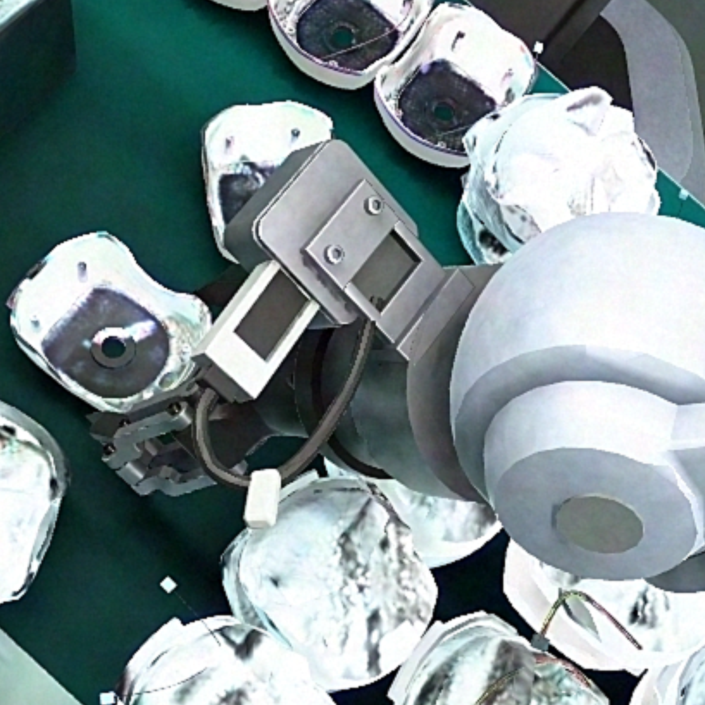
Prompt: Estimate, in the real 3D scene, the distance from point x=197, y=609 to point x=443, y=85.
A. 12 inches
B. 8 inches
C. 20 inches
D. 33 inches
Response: A. 12 inches

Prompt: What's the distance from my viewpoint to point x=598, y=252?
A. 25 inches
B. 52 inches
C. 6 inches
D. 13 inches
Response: D. 13 inches

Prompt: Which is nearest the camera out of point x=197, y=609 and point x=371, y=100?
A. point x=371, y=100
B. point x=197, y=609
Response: B. point x=197, y=609

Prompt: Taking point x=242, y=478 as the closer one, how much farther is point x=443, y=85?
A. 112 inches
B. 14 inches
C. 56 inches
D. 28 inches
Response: B. 14 inches

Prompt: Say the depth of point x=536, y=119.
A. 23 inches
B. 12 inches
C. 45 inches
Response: A. 23 inches

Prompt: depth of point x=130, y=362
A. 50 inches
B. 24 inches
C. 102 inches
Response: B. 24 inches

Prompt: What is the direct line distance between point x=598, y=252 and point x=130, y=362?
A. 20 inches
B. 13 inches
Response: B. 13 inches

